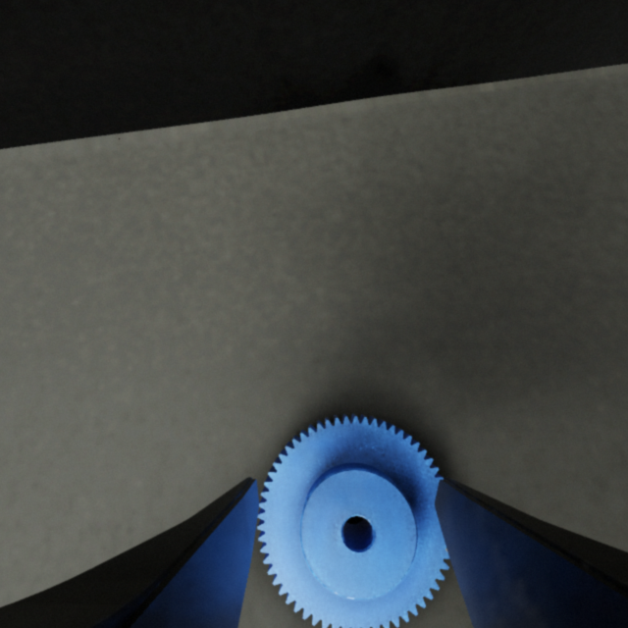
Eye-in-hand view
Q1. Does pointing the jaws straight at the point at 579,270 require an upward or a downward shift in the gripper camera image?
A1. Up.

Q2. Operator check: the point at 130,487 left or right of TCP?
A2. Left.

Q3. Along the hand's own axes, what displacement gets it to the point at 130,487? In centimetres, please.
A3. Left: 7.4 centimeters, then down: 2.3 centimeters, then forward: 1.7 centimeters.

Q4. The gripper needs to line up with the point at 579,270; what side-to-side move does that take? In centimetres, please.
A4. Right: 9.7 centimeters.

